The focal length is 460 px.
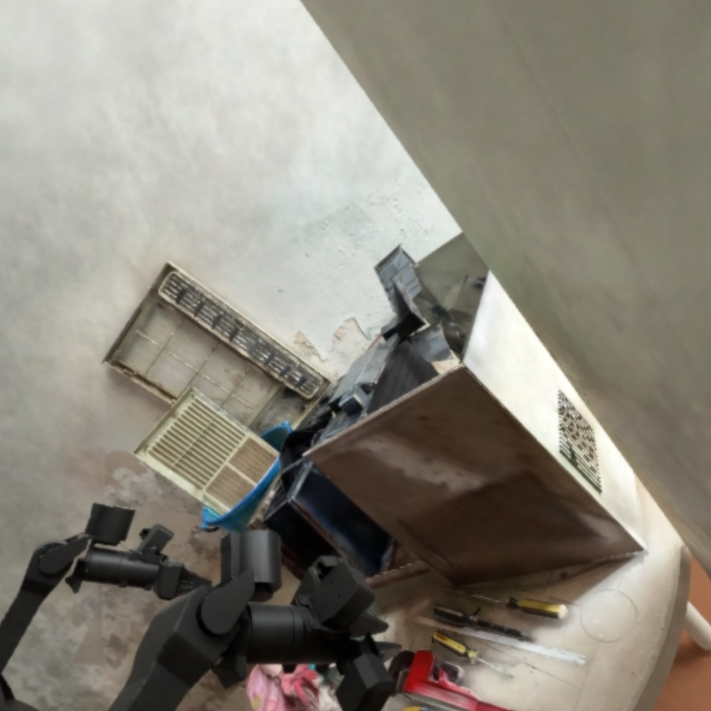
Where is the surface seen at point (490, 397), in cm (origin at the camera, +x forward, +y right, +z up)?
(48.2, 14.5, -5.3)

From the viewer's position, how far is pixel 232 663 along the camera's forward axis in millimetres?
379

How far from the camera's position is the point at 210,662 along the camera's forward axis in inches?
13.63

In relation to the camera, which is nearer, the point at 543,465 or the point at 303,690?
the point at 543,465

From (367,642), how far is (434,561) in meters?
0.263

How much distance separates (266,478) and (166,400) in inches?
15.28

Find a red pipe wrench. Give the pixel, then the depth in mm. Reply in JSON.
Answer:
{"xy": [422, 683], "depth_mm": 580}

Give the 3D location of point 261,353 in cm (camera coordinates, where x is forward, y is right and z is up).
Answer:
(115.3, -22.6, -1.8)

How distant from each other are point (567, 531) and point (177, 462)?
2.910ft

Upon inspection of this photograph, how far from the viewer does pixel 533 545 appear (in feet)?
1.937

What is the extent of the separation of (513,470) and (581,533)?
137mm

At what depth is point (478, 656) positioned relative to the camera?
568 millimetres

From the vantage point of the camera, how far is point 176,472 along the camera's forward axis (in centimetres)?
109.5

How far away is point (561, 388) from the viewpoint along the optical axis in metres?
0.614

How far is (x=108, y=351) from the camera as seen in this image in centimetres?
111.8

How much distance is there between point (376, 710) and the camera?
39.1 centimetres

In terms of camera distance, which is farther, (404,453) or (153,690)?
(404,453)

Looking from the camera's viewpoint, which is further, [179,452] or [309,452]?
[179,452]

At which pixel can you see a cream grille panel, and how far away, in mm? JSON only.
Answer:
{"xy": [220, 465], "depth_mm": 1120}
